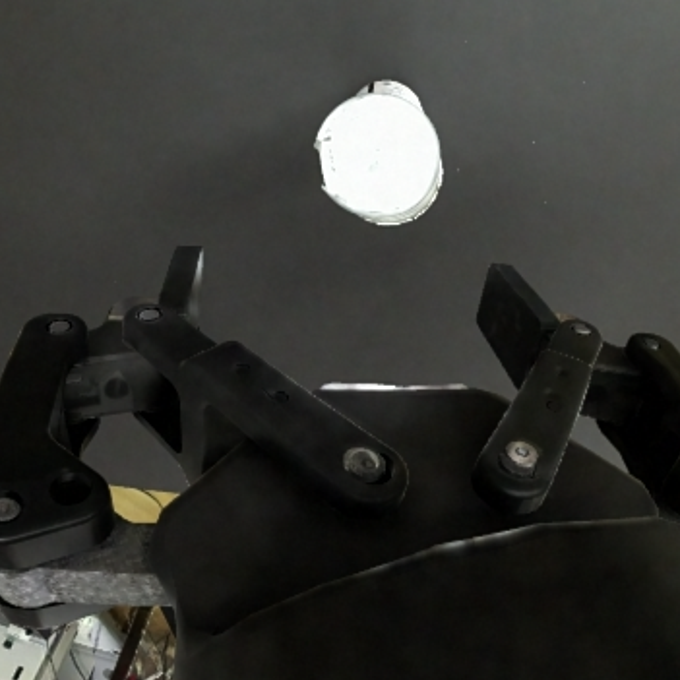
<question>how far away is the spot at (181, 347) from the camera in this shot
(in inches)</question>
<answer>around 3.9 inches</answer>
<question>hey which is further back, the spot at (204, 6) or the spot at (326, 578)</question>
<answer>the spot at (204, 6)</answer>
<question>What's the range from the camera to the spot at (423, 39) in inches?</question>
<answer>around 15.1 inches</answer>
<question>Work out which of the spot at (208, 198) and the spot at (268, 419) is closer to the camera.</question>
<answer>the spot at (268, 419)</answer>
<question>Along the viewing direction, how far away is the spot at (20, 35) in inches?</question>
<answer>around 15.4 inches</answer>
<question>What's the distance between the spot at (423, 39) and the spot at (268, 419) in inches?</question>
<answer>around 15.6 inches</answer>
